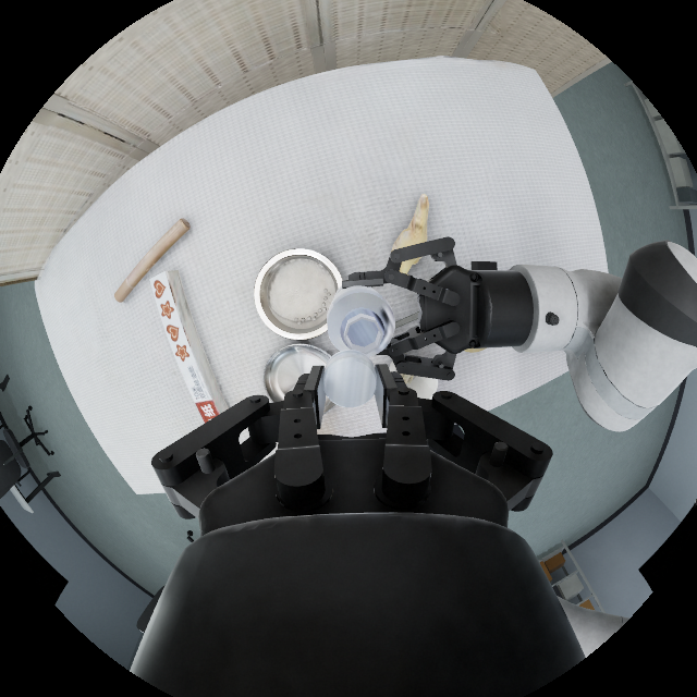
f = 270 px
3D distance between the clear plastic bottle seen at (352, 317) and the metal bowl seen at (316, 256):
22.0 centimeters
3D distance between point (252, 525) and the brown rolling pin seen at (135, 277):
54.7 centimeters
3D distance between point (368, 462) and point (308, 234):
39.1 centimeters
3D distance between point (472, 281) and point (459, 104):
40.6 centimeters
